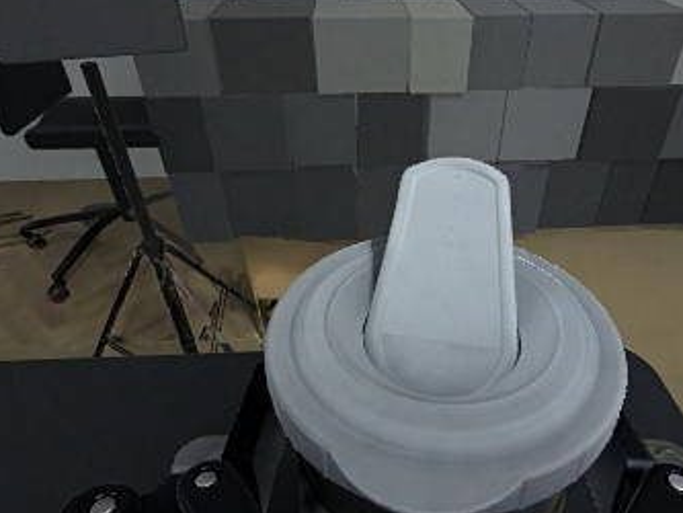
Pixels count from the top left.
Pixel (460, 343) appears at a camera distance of 11.2 centimetres.
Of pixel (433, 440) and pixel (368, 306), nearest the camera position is pixel (433, 440).
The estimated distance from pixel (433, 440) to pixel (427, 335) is 2.7 centimetres.
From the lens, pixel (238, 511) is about 9.6 centimetres away.
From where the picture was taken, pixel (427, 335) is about 11.4 centimetres away.
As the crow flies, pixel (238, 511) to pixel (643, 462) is 8.8 centimetres.
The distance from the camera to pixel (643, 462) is 10.3 centimetres.
